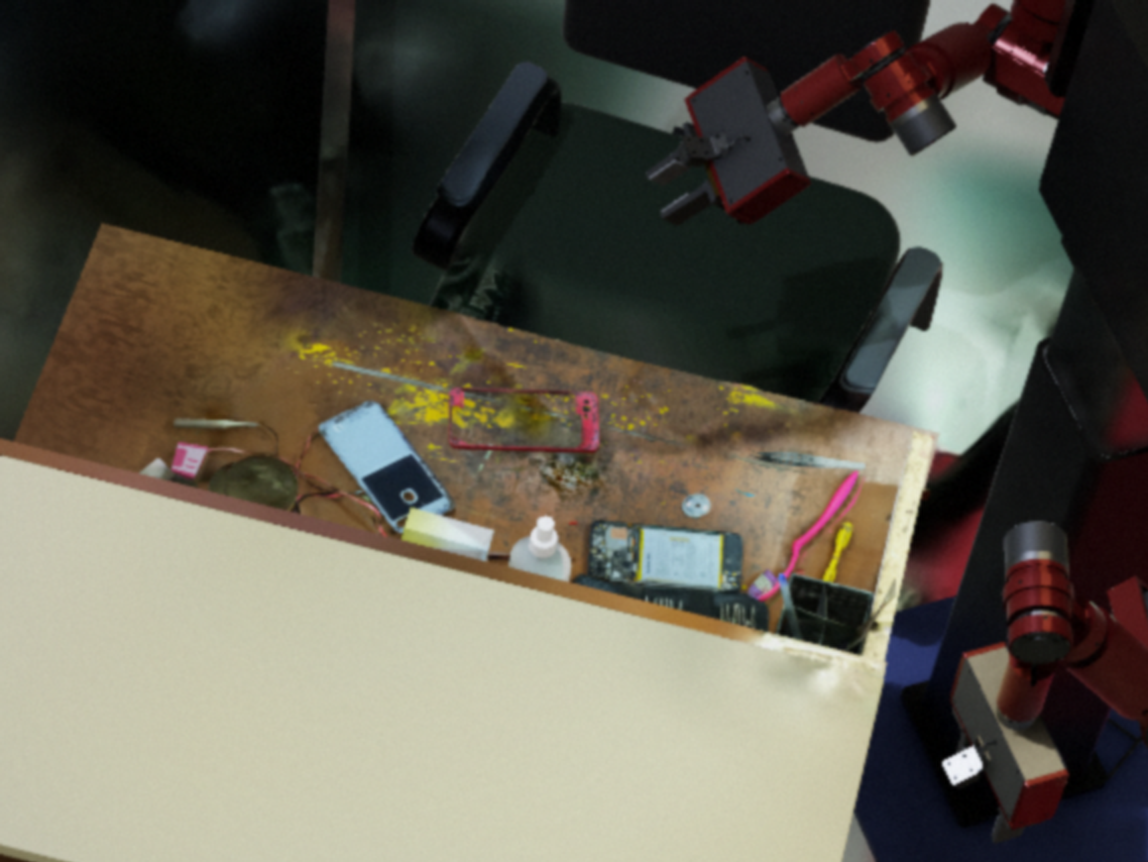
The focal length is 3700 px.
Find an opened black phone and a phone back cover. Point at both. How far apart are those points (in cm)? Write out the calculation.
Opened black phone: pixel (676, 566), depth ≈ 376.6 cm
Phone back cover: pixel (402, 473), depth ≈ 378.2 cm
Offset across the image ≈ 29.6 cm
Depth offset = 378.2 - 376.6 = 1.6 cm
Distance = sqrt(offset across the image^2 + depth offset^2) = sqrt(29.6^2 + 1.6^2) = 29.6 cm
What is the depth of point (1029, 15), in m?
3.92
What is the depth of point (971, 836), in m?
4.47
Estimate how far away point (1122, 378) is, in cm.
375.3
